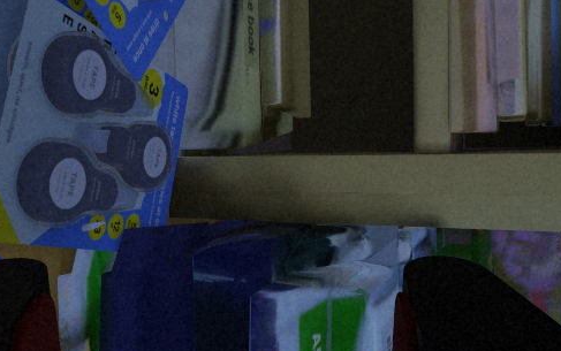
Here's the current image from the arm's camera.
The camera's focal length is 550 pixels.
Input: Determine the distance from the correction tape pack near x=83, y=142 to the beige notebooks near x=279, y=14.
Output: roughly 21.2 cm
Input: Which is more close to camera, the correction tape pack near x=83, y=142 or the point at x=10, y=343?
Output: the point at x=10, y=343
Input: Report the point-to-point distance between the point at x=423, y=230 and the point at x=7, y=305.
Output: roughly 34.2 cm
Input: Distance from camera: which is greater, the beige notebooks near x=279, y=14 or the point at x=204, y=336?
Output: the beige notebooks near x=279, y=14
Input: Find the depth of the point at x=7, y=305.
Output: roughly 14.2 cm
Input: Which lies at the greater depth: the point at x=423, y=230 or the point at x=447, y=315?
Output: the point at x=423, y=230
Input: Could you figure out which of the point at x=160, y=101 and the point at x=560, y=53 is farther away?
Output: the point at x=560, y=53
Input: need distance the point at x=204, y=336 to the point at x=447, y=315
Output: roughly 25.4 cm
